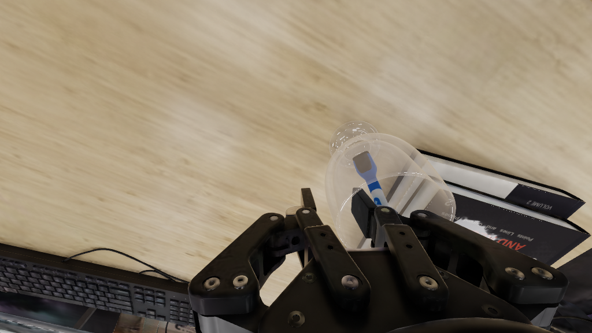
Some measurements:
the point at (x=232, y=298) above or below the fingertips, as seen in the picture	below
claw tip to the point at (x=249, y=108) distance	14.6 cm
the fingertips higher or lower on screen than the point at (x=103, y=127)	lower
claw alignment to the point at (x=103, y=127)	left 26.3 cm, up 4.3 cm
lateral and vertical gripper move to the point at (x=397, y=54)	right 7.7 cm, up 11.9 cm
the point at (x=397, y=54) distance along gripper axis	8.3 cm
